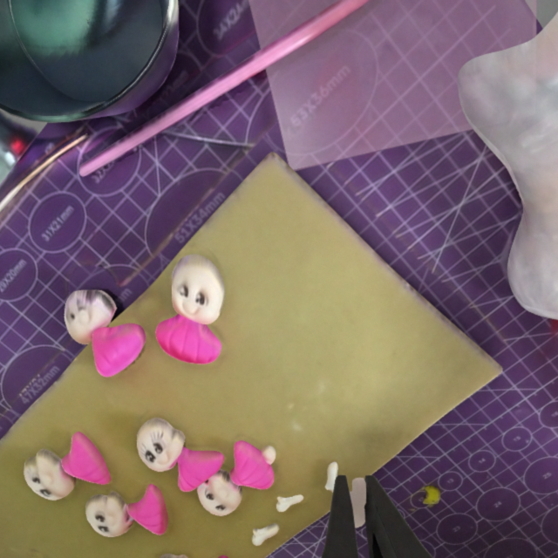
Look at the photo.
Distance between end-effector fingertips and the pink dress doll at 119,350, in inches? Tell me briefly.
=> Approximately 4.4 inches.
